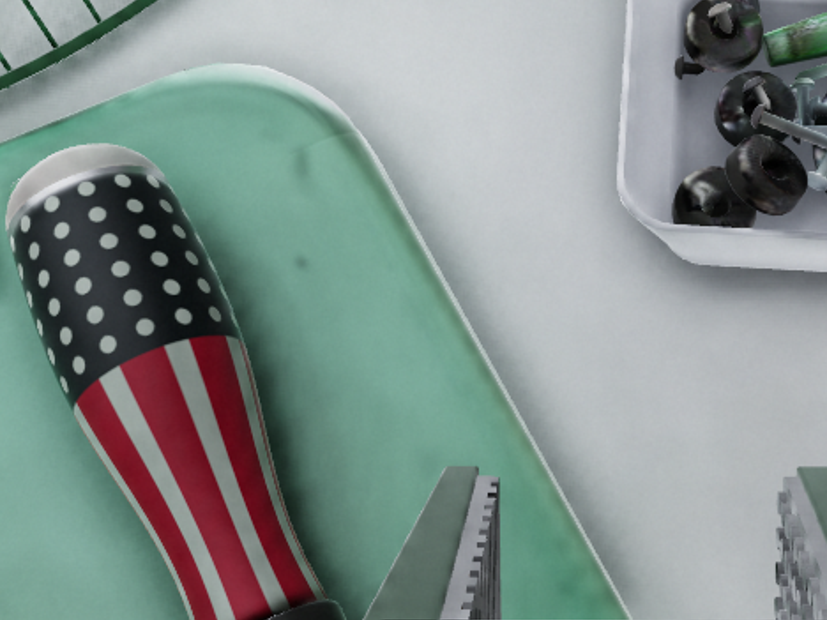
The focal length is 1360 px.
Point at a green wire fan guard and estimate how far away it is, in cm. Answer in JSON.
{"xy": [11, 75], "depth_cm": 31.4}
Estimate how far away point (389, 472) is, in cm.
25.6
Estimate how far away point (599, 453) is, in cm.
28.7
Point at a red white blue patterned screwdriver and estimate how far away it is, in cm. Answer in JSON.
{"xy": [119, 271], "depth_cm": 23.7}
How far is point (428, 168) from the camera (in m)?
0.312
